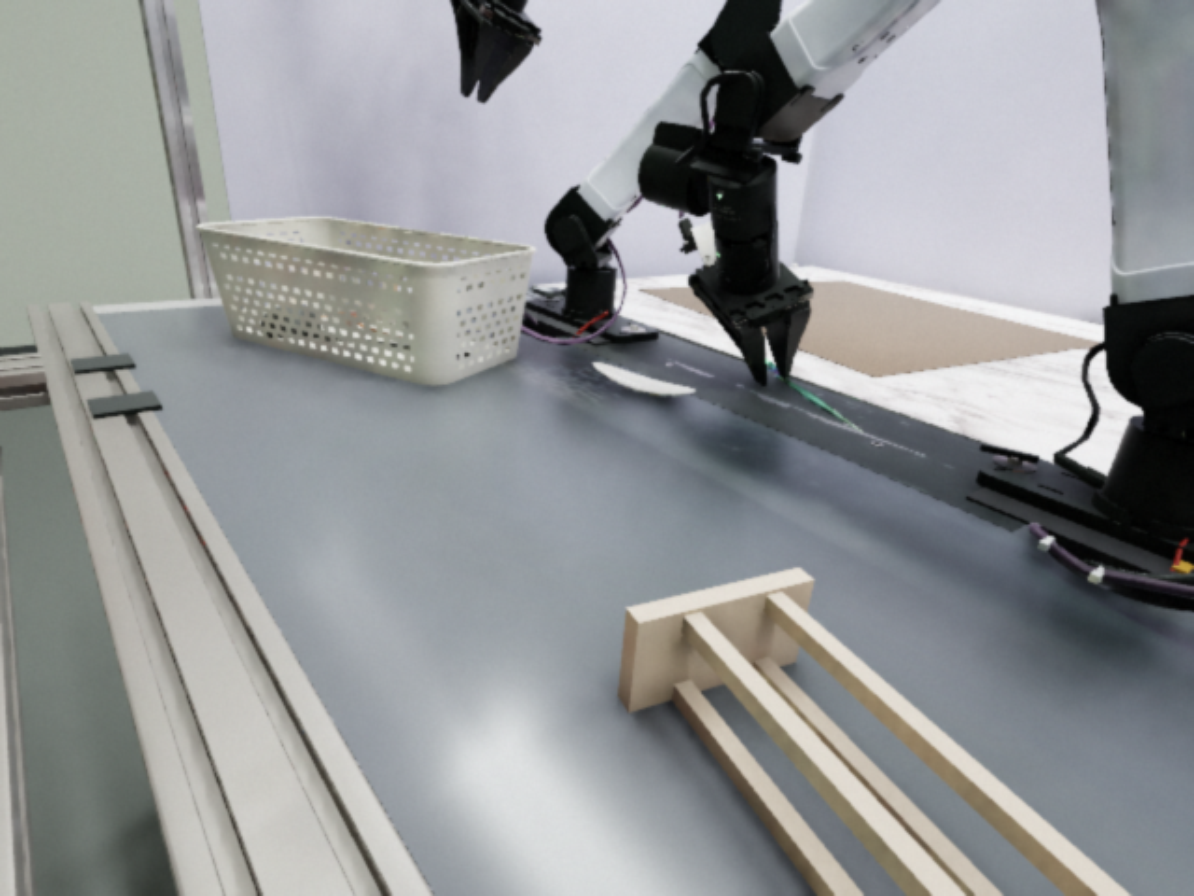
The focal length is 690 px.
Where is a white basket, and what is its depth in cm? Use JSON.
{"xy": [433, 286], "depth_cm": 57.9}
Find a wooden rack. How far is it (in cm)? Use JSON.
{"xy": [694, 631], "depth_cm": 26.3}
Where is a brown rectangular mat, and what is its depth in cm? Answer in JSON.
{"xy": [851, 338], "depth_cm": 89.3}
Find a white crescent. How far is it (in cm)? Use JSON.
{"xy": [648, 383], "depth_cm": 64.2}
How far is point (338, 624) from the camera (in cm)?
31.7
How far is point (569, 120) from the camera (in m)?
1.101
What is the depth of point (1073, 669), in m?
0.322
